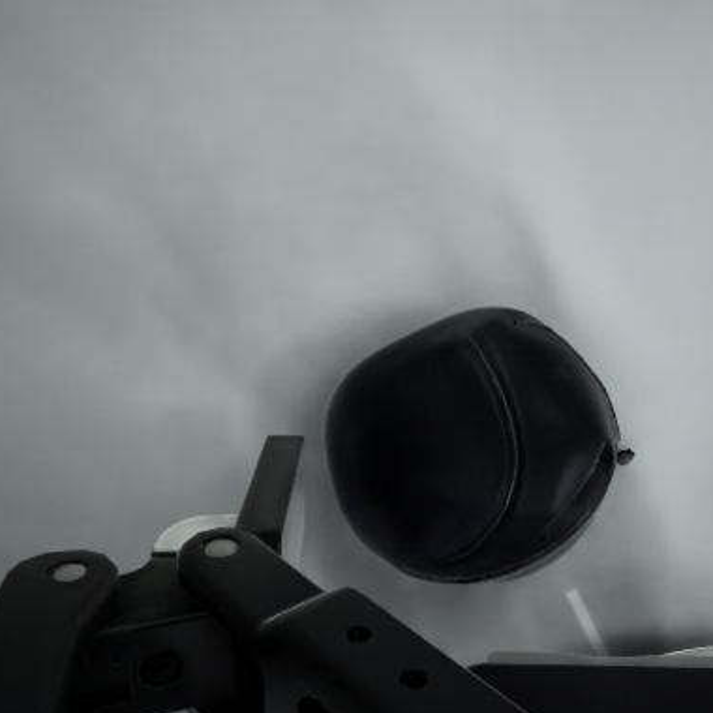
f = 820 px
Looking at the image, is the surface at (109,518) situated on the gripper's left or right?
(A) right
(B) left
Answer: (B) left
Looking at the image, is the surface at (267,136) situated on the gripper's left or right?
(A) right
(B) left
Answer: (B) left
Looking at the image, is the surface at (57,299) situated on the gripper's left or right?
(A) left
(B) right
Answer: (A) left
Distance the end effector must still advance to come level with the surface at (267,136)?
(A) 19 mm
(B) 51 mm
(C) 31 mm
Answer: (A) 19 mm
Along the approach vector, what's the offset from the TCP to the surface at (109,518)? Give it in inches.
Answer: 0.7 in
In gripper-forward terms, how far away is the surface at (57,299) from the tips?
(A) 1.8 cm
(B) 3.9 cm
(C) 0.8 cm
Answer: (A) 1.8 cm
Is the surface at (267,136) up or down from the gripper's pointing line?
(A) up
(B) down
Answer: (A) up
